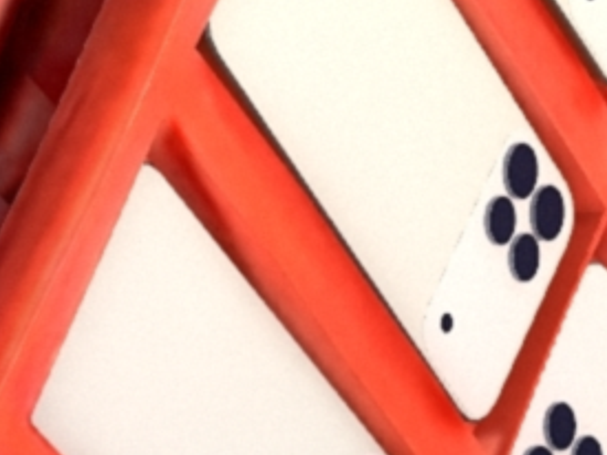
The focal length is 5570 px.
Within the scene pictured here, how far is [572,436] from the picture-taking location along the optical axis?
1487mm

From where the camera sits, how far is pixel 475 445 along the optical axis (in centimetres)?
144.7

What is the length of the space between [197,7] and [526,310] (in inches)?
6.82

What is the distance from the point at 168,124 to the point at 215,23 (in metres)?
0.036

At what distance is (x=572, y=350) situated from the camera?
1.490 meters

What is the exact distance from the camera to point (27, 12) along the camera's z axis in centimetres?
137.7

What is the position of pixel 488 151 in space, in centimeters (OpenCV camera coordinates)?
(4.8, -2.0, 145.8)

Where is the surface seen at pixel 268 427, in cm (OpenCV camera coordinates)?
(-0.9, 4.9, 137.9)

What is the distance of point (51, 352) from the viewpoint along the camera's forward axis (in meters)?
1.297

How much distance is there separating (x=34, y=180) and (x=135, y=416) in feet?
0.202

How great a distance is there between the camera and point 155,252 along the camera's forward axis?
1.339 m

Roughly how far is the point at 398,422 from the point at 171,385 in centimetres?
9.1

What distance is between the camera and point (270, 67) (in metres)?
1.376

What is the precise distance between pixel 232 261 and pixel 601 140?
15.8 cm

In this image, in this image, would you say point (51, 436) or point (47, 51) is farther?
point (47, 51)

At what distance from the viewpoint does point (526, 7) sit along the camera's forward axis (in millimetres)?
1464

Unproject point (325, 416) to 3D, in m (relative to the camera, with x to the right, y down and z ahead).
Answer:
(0.006, 0.047, 1.399)

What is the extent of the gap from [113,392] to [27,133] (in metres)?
0.082

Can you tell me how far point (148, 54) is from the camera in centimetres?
133.4
